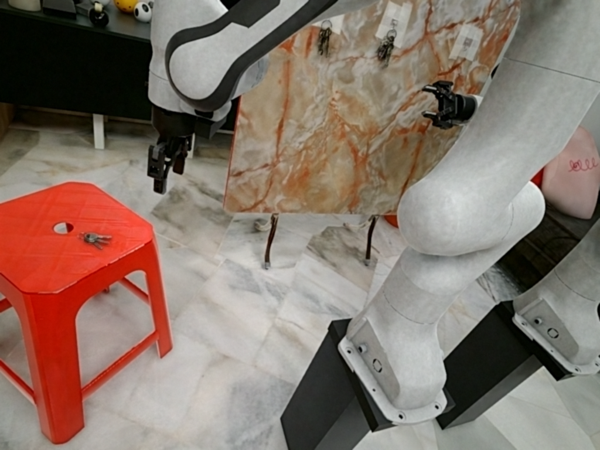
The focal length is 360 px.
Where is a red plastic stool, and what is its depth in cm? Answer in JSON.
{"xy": [49, 324], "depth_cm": 64.6}
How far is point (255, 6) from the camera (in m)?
0.40
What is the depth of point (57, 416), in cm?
76.9
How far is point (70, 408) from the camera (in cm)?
78.2
